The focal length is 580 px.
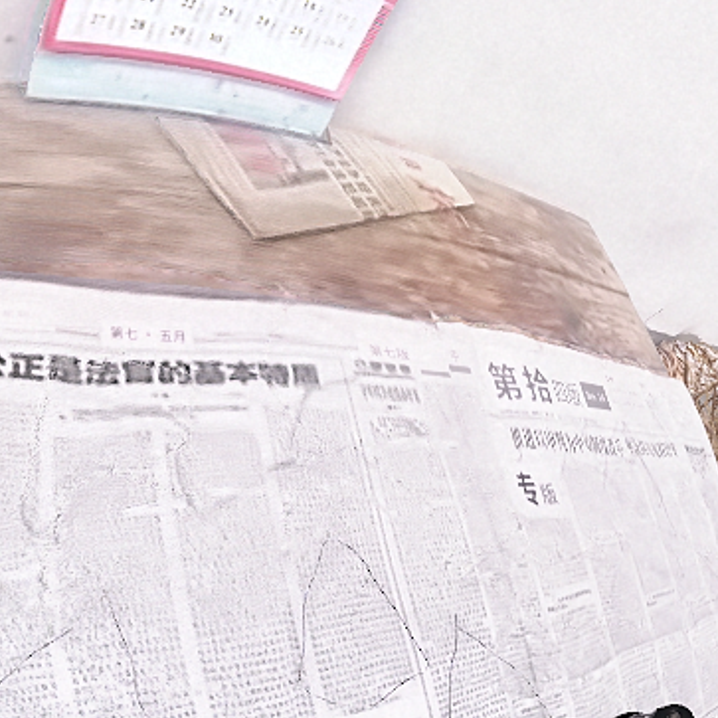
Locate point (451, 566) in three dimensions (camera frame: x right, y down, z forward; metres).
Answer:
(0.054, 0.118, 0.315)

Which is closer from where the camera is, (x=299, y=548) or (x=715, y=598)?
(x=299, y=548)

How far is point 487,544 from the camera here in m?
0.337

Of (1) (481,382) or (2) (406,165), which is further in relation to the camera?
(2) (406,165)

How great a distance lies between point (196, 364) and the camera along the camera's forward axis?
30.8 centimetres

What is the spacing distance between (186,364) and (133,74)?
248mm

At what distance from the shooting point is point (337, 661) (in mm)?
251

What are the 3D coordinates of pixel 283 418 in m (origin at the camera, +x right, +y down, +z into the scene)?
(-0.041, 0.032, 0.317)

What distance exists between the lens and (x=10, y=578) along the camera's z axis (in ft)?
0.661

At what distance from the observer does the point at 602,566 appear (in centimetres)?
38.2

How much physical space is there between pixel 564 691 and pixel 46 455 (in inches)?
12.83

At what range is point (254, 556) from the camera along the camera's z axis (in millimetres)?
260

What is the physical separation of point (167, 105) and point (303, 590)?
1.219 feet

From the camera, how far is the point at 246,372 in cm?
32.1

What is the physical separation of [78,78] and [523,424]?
0.423m

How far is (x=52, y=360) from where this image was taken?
26.6 centimetres

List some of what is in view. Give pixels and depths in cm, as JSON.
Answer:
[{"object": "pale folded newspaper", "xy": [331, 182], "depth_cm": 46.0}]

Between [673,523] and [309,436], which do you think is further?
[673,523]
